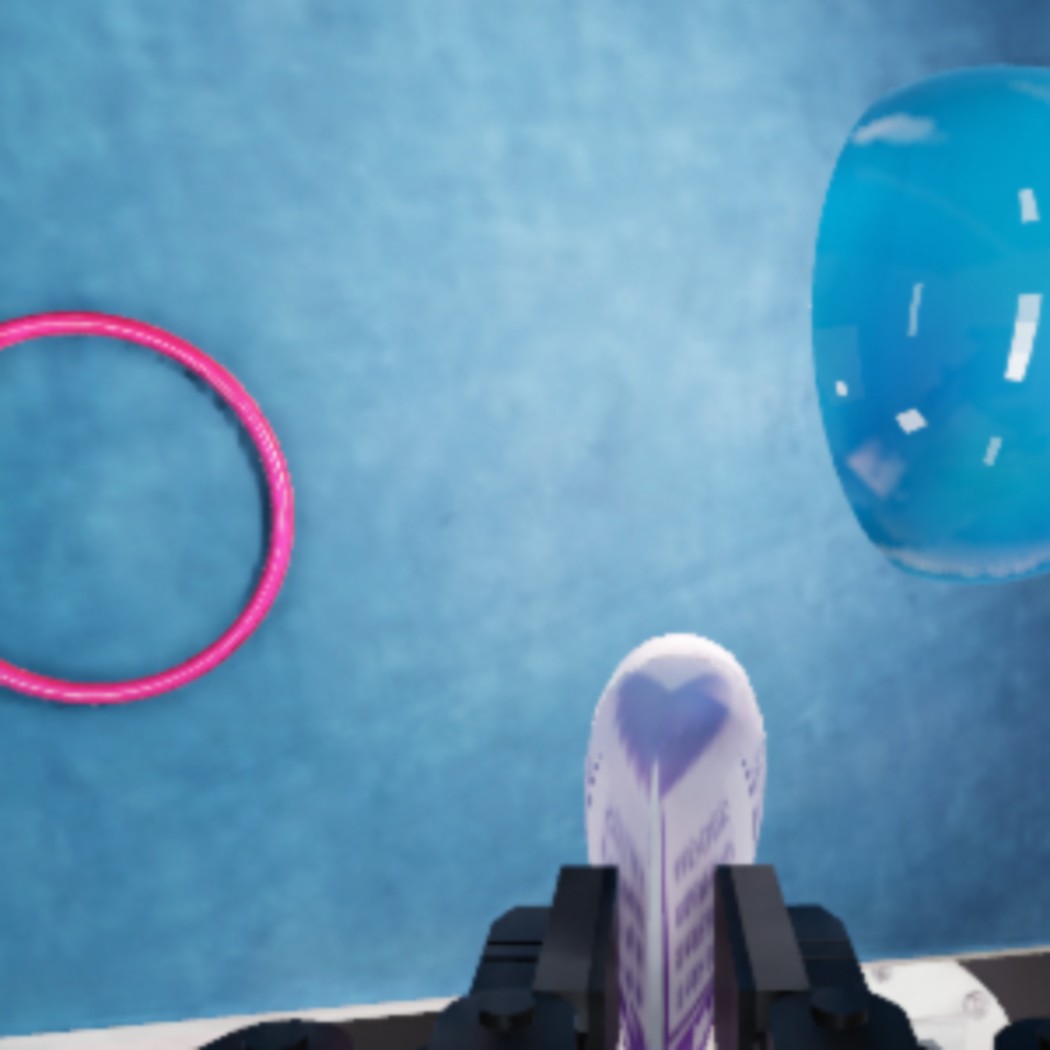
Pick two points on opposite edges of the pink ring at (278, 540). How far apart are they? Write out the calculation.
Physical size ≈ 11.7 cm
Opposite edges: (82, 312), (82, 703)
Size in the image = 703 − 312 = 391 px
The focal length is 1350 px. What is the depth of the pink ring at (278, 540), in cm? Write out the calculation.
Depth = focal length × physical size ÷ size in the image = 1350 × 11.7 ÷ 391 = 40.4 cm
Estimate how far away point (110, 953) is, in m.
0.44
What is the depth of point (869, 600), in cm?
49.0
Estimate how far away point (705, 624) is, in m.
0.47
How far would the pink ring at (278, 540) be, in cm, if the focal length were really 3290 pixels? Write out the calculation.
Depth = focal length × physical size ÷ size in the image = 3290 × 11.7 ÷ 391 = 98.4 cm
